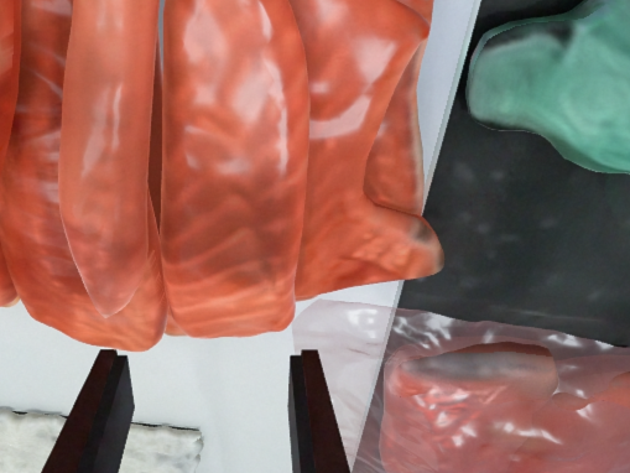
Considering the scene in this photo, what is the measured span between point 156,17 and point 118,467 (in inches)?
4.33

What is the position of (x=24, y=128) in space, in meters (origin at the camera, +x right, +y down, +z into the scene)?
(-0.081, -0.030, 0.135)

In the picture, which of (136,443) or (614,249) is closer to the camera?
(614,249)

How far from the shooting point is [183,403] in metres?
0.289

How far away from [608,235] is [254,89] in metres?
0.183

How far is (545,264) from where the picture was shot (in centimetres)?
25.3

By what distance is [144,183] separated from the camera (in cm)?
14.2

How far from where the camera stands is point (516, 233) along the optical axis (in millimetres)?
240

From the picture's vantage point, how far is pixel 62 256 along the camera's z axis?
0.161 meters

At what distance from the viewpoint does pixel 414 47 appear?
0.504ft

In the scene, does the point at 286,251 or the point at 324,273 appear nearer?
the point at 286,251

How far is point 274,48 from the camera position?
13.2 centimetres

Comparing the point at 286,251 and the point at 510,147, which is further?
the point at 510,147

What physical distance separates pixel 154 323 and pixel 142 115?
0.090 metres

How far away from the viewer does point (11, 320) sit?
240 millimetres

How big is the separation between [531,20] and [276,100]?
0.092 meters

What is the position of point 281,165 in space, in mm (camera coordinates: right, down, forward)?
(-10, -20, 148)
